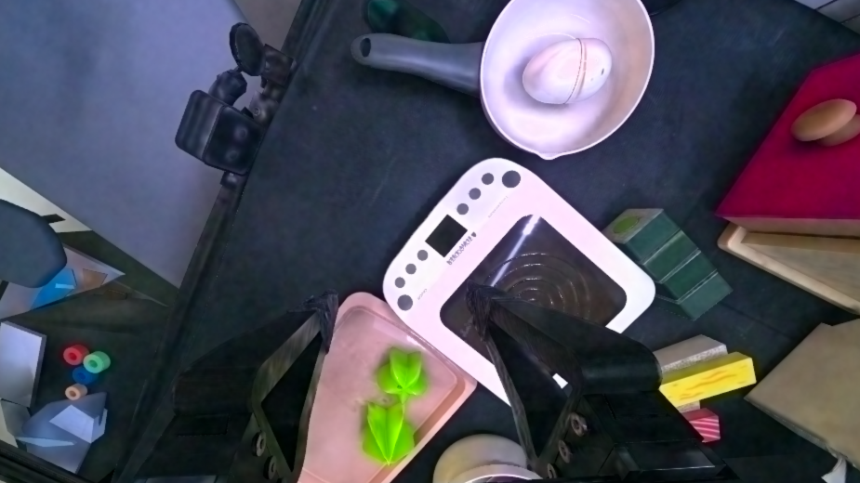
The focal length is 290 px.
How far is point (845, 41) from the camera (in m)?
0.219
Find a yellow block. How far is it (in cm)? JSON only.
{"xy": [679, 382], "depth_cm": 24.1}
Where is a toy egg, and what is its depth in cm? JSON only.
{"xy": [564, 78], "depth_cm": 19.6}
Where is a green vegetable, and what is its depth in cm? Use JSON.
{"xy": [403, 376], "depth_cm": 25.1}
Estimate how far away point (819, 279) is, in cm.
23.7
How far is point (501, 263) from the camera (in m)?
0.227
